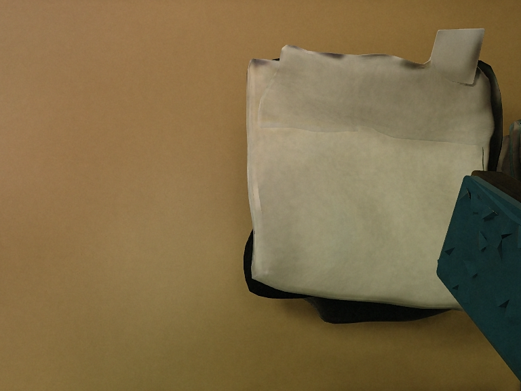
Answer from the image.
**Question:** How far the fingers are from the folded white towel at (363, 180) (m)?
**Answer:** 0.181

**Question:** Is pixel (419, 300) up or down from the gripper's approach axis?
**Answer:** down

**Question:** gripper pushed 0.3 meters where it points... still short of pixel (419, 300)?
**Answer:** No.

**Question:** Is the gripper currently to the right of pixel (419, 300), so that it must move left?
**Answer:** No.

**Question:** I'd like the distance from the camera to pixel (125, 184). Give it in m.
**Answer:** 0.284

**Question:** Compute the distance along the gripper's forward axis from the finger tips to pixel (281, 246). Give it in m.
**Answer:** 0.122

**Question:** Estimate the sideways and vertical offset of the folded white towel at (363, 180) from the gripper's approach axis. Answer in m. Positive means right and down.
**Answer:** (+0.077, +0.052)

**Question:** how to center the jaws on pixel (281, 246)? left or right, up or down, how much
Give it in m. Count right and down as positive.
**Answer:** (+0.024, +0.079)

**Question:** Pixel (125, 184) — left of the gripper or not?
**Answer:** Yes.

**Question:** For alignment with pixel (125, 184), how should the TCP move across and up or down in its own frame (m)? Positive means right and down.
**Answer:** (-0.084, +0.070)

